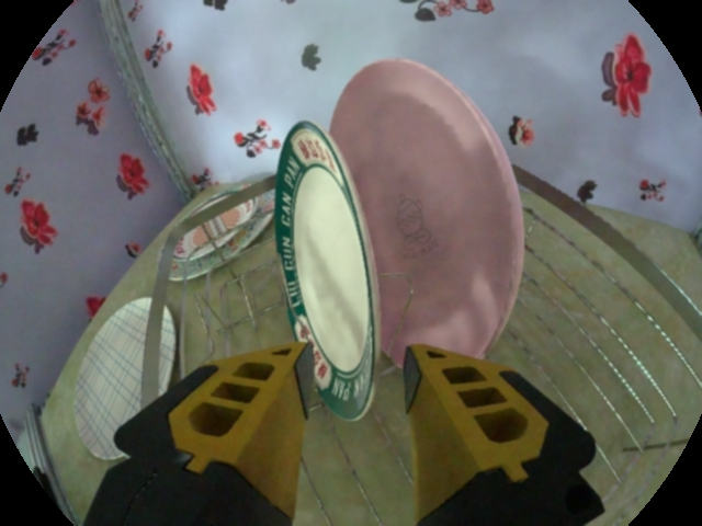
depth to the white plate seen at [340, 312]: 148 millimeters.
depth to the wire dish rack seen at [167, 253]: 201 millimeters.
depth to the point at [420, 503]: 52 millimeters.
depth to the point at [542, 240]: 262 millimeters.
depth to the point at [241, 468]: 32 millimeters.
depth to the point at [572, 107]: 213 millimeters.
